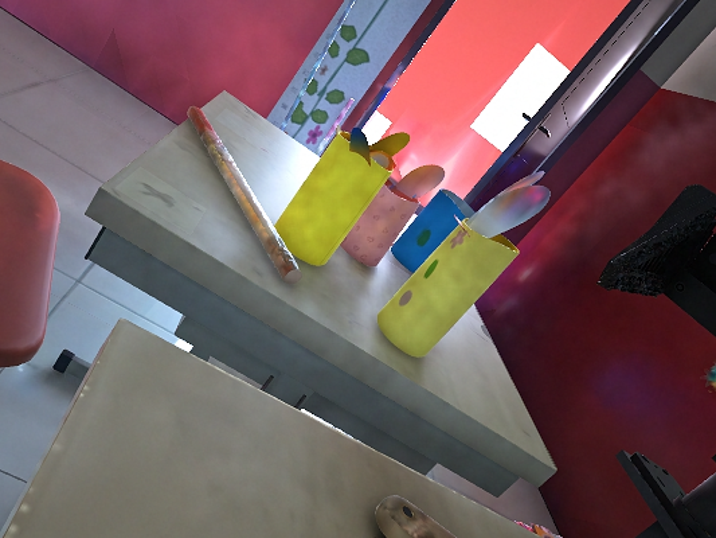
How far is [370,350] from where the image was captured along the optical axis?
1.694 feet

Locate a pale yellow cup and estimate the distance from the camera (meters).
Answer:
[411, 327], 0.551 meters

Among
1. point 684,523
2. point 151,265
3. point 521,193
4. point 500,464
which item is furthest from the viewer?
point 684,523

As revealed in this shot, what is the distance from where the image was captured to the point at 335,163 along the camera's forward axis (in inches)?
21.57

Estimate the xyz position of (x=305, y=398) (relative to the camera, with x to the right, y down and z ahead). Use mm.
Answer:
(-48, 120, 527)

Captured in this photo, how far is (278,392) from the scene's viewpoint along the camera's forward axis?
52.3 centimetres

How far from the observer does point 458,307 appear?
544 mm

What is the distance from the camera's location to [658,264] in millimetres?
331

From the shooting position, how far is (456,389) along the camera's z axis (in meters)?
0.574

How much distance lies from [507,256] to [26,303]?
60.1cm

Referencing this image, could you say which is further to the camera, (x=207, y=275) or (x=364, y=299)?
(x=364, y=299)

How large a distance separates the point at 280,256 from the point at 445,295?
0.157 m

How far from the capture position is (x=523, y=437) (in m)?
0.586

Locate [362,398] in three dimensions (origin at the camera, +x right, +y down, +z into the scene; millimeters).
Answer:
(4, 119, 529)

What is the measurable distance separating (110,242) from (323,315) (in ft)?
0.618

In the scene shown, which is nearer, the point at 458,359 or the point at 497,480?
the point at 497,480

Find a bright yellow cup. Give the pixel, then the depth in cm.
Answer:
(329,197), 55.4 cm

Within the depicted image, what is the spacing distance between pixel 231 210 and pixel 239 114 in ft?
1.278

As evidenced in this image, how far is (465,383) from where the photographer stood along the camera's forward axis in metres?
0.602
